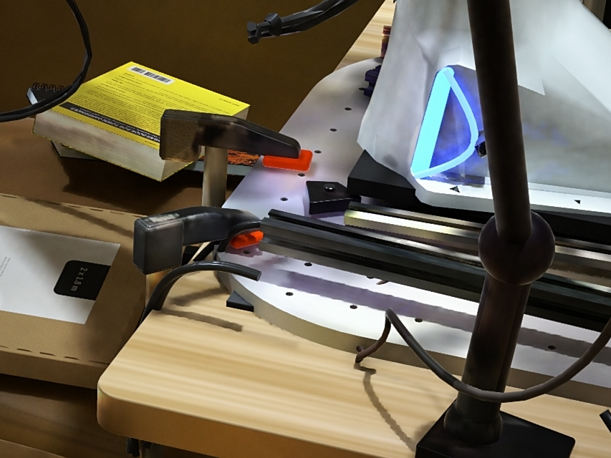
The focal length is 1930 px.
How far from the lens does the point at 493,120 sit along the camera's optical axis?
0.883 meters

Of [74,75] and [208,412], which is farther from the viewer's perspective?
[74,75]

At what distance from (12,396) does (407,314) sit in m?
0.529

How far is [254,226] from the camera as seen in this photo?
3.889 ft

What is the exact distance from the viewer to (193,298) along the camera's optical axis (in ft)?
3.846

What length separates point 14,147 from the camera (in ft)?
6.415

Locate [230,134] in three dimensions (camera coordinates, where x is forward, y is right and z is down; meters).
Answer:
(1.303, -0.051, -0.064)

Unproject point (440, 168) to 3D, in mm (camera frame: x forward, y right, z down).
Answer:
(1231, 86, -39)

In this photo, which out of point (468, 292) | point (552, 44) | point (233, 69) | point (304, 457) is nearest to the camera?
point (304, 457)

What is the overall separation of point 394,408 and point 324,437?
2.01 inches

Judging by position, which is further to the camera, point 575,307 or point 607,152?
point 607,152

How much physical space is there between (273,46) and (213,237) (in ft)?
2.724

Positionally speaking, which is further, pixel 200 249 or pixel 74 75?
pixel 74 75

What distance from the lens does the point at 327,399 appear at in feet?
3.546

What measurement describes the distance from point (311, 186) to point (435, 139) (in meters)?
0.089

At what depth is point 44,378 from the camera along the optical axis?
61.45 inches

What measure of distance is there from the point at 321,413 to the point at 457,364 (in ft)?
0.301

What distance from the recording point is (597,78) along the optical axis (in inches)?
47.97

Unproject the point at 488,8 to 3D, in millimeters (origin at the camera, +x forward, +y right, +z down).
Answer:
(810, 76, -92)

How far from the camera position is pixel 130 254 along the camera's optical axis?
168.7 cm

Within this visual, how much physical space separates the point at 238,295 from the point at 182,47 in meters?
0.892

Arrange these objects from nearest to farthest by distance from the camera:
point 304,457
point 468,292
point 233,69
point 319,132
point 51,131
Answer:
1. point 304,457
2. point 468,292
3. point 319,132
4. point 51,131
5. point 233,69

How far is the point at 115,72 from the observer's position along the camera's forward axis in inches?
76.11
